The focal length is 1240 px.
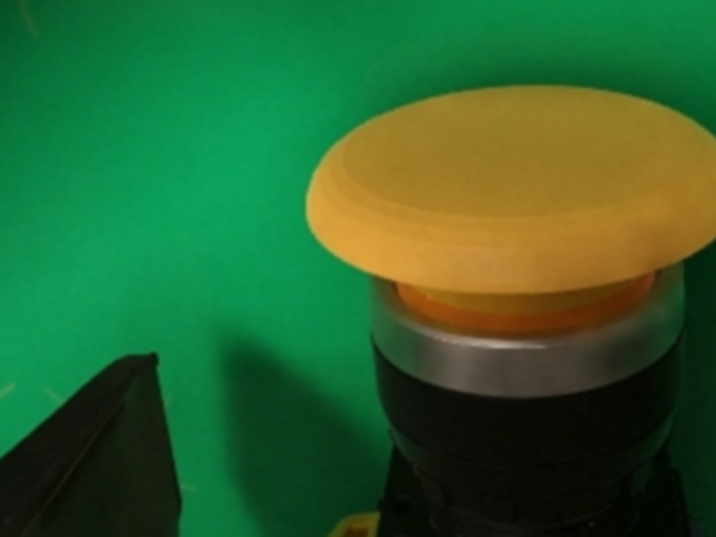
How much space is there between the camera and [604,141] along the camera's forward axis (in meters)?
0.104

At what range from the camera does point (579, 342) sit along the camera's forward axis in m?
0.100

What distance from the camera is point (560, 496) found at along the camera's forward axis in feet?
0.353

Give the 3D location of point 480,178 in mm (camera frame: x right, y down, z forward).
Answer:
(10, -7, 100)

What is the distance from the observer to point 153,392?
0.119m

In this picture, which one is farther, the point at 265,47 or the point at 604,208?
the point at 265,47

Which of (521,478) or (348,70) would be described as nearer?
(521,478)

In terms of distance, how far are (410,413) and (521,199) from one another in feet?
0.078

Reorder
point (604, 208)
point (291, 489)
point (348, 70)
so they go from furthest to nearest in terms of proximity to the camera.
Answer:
point (291, 489) > point (348, 70) > point (604, 208)

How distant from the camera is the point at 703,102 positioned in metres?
0.123

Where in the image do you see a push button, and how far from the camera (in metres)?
(558,459), 0.104 metres

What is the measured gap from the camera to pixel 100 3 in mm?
127

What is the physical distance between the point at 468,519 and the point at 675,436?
0.113 feet

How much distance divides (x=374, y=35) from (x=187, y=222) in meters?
0.029

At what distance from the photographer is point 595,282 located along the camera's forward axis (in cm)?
9.2

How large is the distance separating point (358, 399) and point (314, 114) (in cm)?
3.3

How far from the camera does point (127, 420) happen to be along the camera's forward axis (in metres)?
0.112

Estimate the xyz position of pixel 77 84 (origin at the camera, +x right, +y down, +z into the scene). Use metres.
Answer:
(-0.029, -0.019, 0.131)
